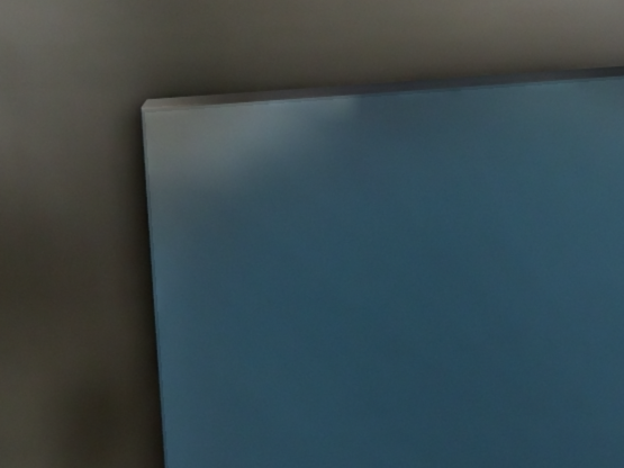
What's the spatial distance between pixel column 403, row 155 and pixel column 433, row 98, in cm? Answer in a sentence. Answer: A straight line from pixel column 403, row 155 to pixel column 433, row 98 would be 0.3 cm long.
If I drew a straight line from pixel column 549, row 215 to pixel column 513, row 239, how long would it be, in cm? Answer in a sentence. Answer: A straight line from pixel column 549, row 215 to pixel column 513, row 239 would be 0.2 cm long.
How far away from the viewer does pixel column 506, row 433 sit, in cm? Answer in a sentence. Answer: The photo places pixel column 506, row 433 at a depth of 8.2 cm.
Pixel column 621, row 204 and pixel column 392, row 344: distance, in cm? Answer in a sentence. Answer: The Euclidean distance from pixel column 621, row 204 to pixel column 392, row 344 measures 1.3 cm.
